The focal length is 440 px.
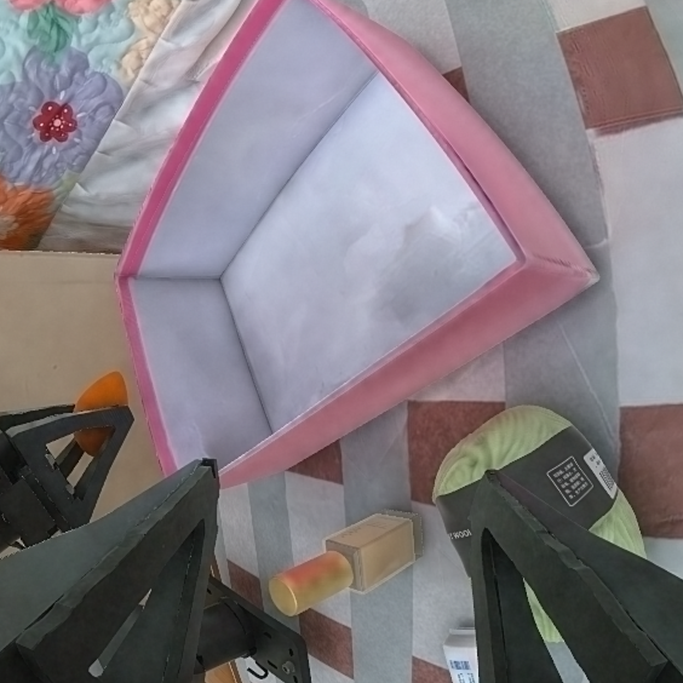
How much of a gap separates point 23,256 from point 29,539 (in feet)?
1.16

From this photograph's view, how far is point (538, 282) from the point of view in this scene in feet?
0.43

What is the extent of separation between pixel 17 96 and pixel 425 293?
0.41 m

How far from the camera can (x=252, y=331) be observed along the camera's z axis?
0.39 m

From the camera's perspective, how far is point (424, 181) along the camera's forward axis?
0.825 feet

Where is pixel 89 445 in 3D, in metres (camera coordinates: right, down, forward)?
(-0.155, 0.064, 0.233)

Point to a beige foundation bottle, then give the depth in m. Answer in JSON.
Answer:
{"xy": [376, 561], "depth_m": 0.235}

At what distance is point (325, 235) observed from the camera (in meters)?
0.31

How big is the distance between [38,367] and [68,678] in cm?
46.8

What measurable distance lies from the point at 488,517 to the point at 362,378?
7.6cm

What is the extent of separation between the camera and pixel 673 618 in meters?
0.03

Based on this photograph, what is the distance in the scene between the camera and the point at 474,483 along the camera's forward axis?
0.553ft

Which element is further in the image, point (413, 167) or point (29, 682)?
point (413, 167)

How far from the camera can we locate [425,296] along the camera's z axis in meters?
0.26

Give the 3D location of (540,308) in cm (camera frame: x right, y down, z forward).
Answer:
(8.8, -1.5, 17.9)

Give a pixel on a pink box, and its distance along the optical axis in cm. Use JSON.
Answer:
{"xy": [267, 353], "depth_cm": 37.2}

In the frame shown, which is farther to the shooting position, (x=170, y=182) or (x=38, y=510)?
(x=170, y=182)

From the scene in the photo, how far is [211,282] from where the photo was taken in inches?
16.39

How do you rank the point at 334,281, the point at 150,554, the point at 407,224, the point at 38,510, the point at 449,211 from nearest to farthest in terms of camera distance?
the point at 150,554 → the point at 38,510 → the point at 449,211 → the point at 407,224 → the point at 334,281
